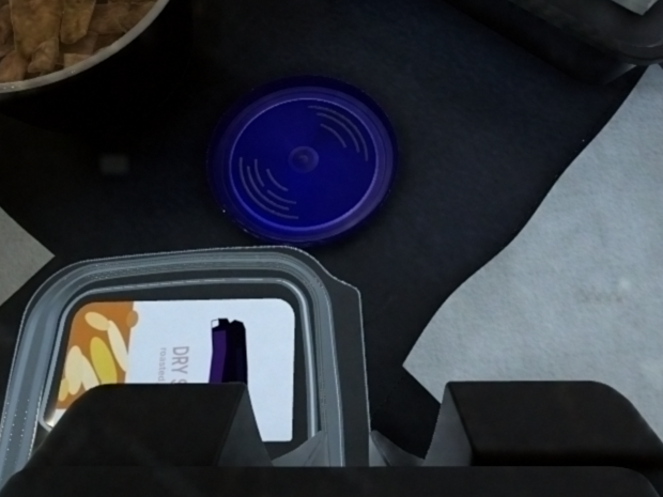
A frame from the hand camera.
Report the depth value at the point at (110, 12).
Answer: 0.181 meters.
What is the direct line distance between the point at (274, 82) and the point at (283, 114)?
Answer: 0.016 meters.
Camera-to-point at (274, 82) range?
Answer: 0.200 meters.
0.083 meters — is the point at (164, 2) closer than that to the camera? Yes or no?
Answer: No.
closer one? the point at (218, 323) / the point at (484, 24)
Answer: The point at (218, 323).
checking depth order, the point at (112, 338) or the point at (283, 114) nearer the camera?
Answer: The point at (112, 338).
how far away is the point at (112, 338) from the point at (484, 24)
Answer: 0.227 meters.
